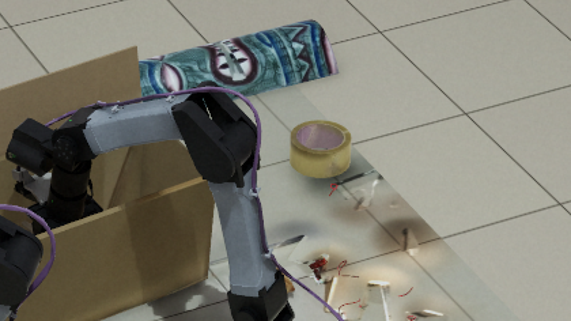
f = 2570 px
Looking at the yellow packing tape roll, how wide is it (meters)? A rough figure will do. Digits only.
0.1
